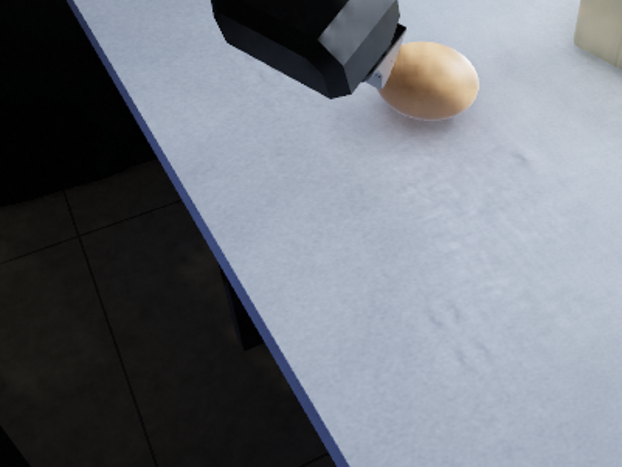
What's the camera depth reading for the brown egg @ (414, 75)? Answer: 40.7 cm
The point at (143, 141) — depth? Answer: 152.1 cm
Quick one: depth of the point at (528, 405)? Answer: 31.1 cm
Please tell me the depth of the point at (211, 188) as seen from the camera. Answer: 41.3 cm
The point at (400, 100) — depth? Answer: 41.7 cm
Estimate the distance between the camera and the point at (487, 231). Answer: 37.7 cm
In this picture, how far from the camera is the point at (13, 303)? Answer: 134.8 cm
